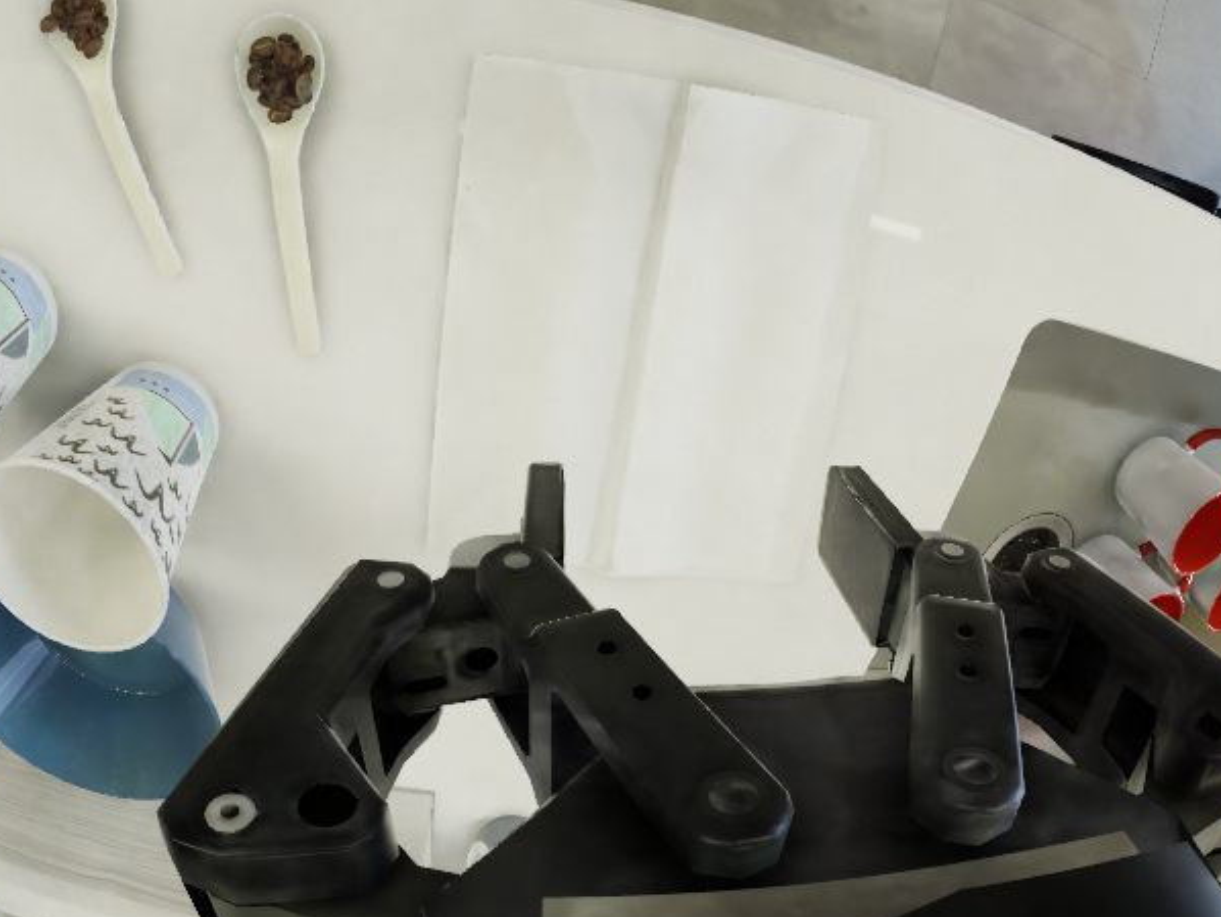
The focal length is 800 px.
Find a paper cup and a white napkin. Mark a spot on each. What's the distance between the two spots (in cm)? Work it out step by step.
Paper cup: at (72, 550), depth ≈ 29.2 cm
White napkin: at (627, 358), depth ≈ 35.5 cm
Gap across the image ≈ 25.4 cm
Depth gap = 35.5 − 29.2 = 6.3 cm
Total distance = √(gap across the image² + depth gap²) = √(25.4² + 6.3²) = 26.2 cm
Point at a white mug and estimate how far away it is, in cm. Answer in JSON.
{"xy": [1197, 532], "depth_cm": 60.2}
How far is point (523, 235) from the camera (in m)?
0.327
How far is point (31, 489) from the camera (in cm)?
27.8
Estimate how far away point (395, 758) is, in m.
0.105
